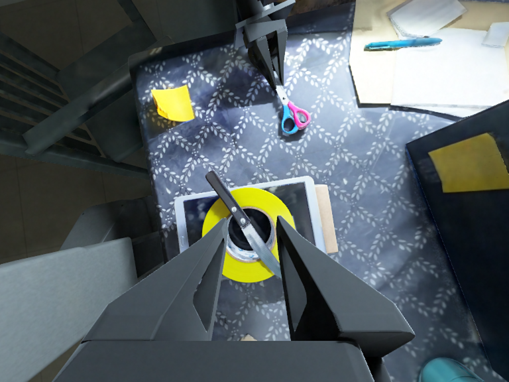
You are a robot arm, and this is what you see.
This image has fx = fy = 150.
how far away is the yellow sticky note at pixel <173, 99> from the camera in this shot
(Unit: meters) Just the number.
0.315

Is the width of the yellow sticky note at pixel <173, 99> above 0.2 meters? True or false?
False

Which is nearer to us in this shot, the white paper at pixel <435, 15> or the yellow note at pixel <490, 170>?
yellow note

